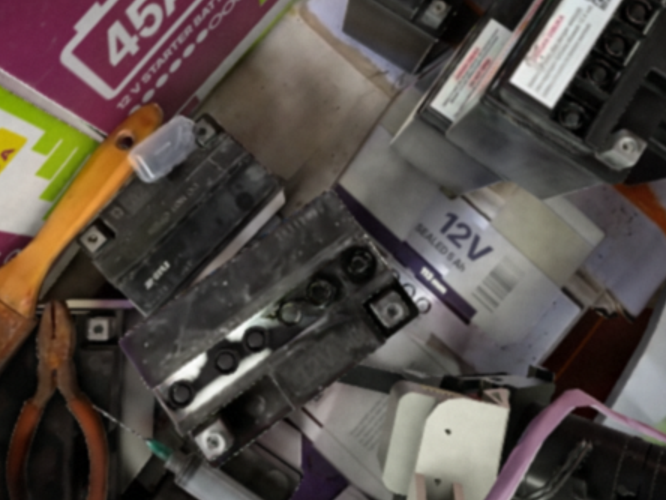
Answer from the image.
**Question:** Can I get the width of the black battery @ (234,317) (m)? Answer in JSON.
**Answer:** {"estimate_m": 0.067}

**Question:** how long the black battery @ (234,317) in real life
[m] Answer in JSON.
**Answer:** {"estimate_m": 0.113}

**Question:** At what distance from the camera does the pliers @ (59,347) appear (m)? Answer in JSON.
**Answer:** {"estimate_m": 0.291}

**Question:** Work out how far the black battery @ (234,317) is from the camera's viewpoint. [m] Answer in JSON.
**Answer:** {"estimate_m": 0.220}

